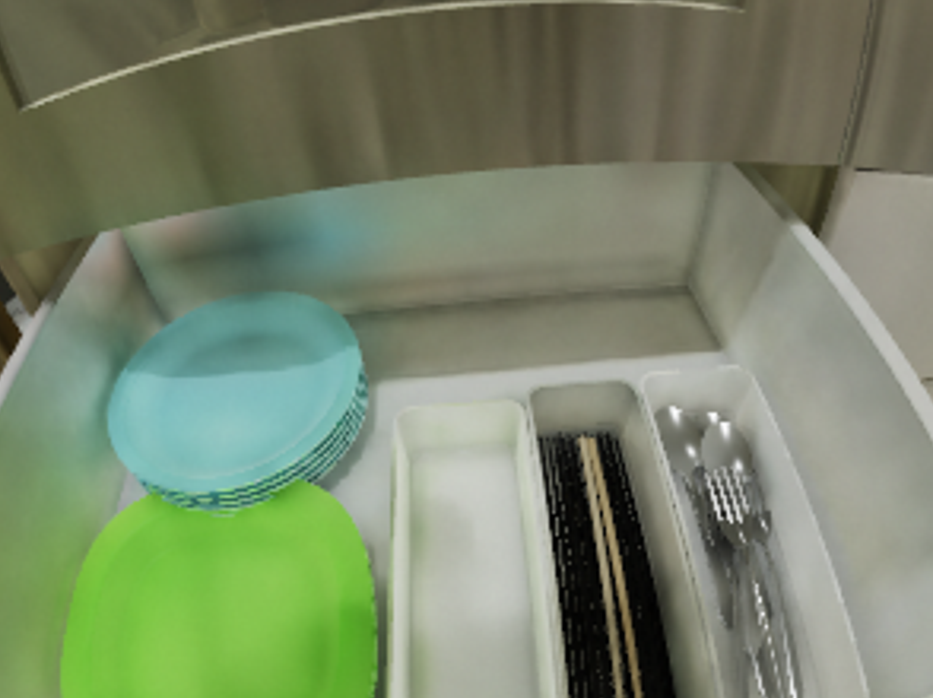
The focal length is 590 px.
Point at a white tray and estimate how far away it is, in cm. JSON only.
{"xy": [445, 550], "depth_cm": 39.1}
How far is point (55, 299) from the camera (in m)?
0.396
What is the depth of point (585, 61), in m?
0.263
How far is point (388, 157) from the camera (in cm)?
30.9
